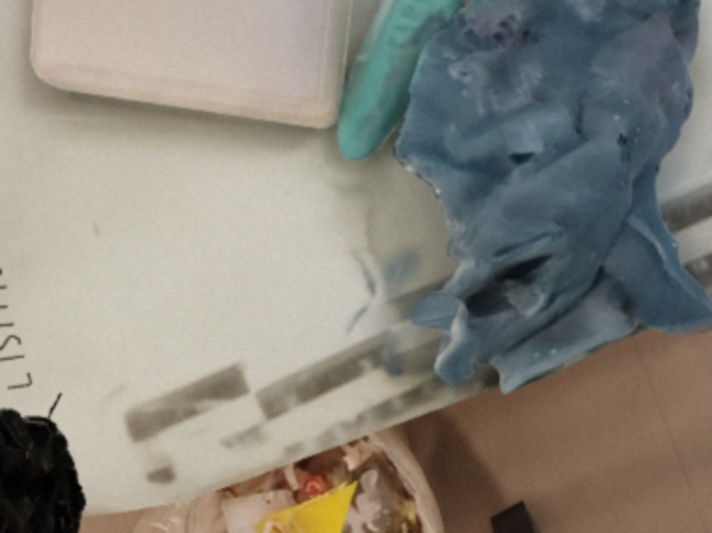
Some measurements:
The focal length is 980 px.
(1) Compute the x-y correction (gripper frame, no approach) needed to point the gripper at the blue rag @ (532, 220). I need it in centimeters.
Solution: right 2, down 5
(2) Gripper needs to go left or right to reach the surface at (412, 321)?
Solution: left
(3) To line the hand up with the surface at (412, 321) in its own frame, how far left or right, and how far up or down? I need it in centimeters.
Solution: left 1, down 9
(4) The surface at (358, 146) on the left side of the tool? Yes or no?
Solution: Yes.
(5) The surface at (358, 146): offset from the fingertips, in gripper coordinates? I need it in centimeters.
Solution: left 3, down 4, forward 19
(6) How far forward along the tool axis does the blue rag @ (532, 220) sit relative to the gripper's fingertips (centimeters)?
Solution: 15
